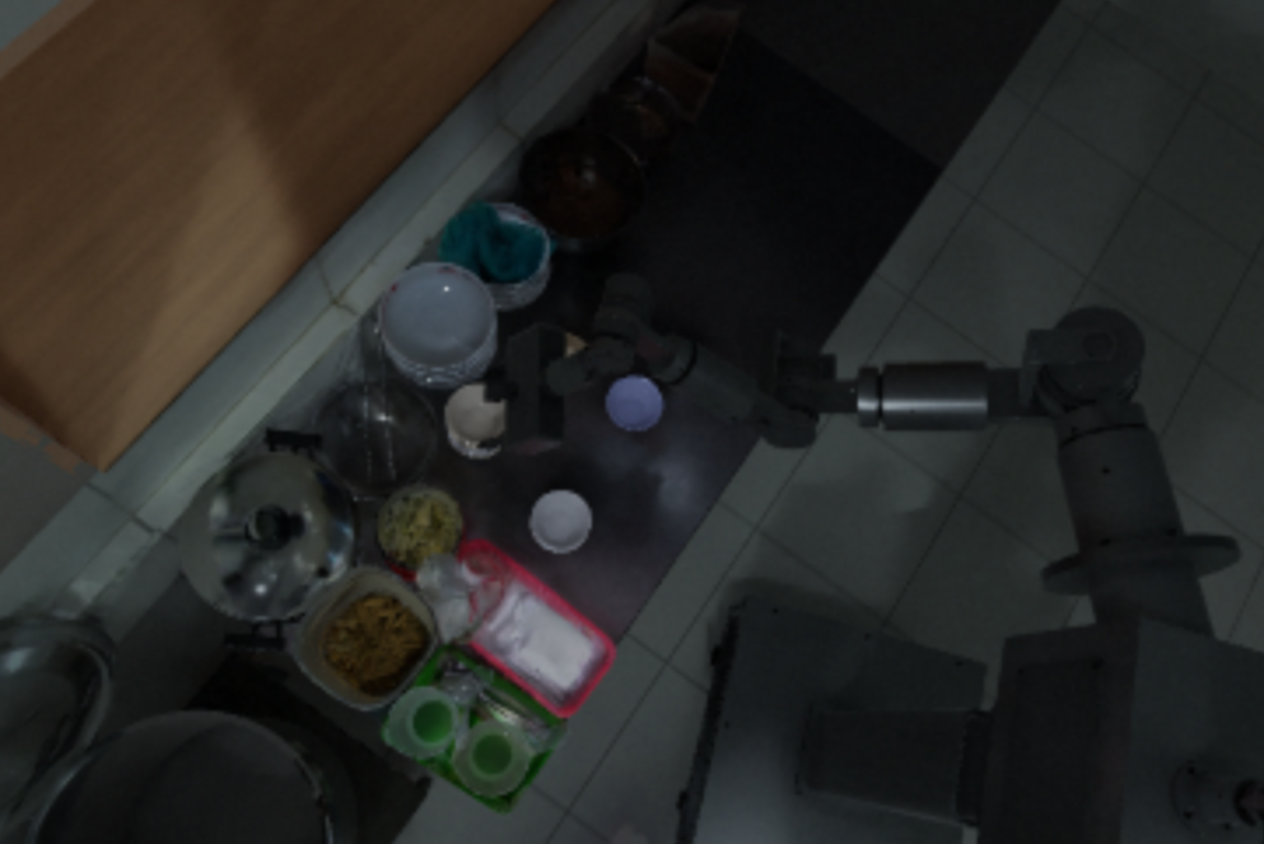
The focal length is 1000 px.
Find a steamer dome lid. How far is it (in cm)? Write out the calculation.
Position in the image: (243, 548)
Opposite edges: (205, 598), (332, 471)
Size in pixels = √((332 − 205)² + (598 − 471)²) = 180 px
Actual size ≈ 23.2 cm
Depth = focal length × actual size ÷ size in pixels = 1000 × 23.2 ÷ 180 = 128.9 cm
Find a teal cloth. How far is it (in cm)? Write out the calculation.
Position in the image: (484, 246)
Opposite edges: (446, 224), (538, 268)
Size in pixels = √((538 − 446)² + (268 − 224)²) = 102 px
Actual size ≈ 15.8 cm
Depth = focal length × actual size ÷ size in pixels = 1000 × 15.8 ÷ 102 = 154.9 cm
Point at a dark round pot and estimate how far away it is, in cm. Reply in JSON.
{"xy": [607, 162], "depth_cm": 171.8}
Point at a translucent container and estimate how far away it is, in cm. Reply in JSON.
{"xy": [418, 733], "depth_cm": 146.2}
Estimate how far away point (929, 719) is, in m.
1.47
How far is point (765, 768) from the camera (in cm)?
192.9
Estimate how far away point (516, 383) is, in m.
1.37
